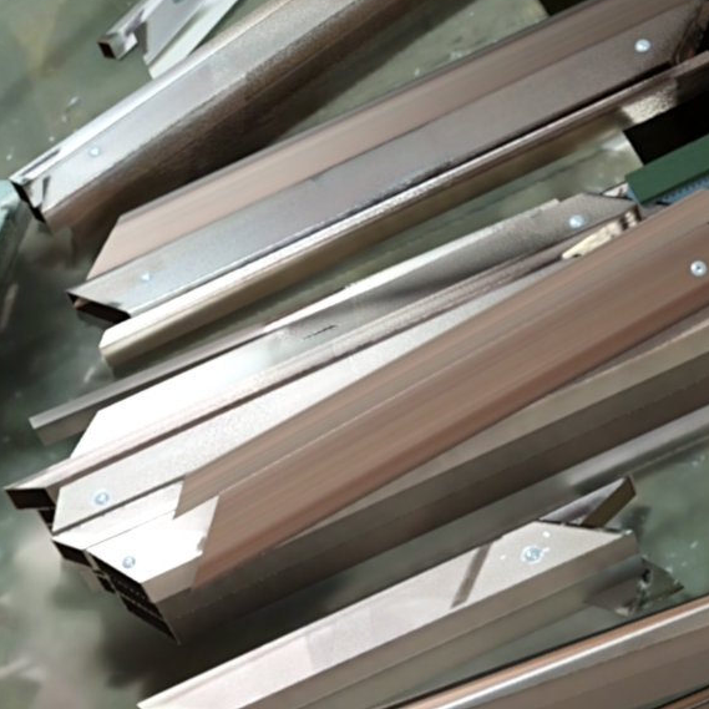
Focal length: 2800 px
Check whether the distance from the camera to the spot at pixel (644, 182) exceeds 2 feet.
Yes.
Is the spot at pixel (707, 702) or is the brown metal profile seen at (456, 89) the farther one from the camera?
The brown metal profile seen at (456, 89).
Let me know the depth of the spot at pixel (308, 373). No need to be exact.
5 feet.
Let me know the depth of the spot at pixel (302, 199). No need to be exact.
5 feet.
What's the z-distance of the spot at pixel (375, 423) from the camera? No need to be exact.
5 feet.
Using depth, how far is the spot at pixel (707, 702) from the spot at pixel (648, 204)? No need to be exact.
1 foot.
